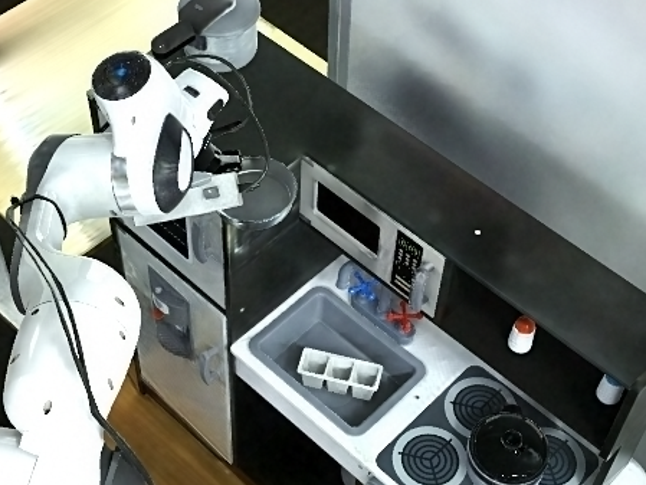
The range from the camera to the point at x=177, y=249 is 190 centimeters.
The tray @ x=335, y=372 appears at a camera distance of 199 centimeters.
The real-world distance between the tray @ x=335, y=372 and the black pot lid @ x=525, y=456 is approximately 38 centimeters.
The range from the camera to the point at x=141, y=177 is 127 centimeters.
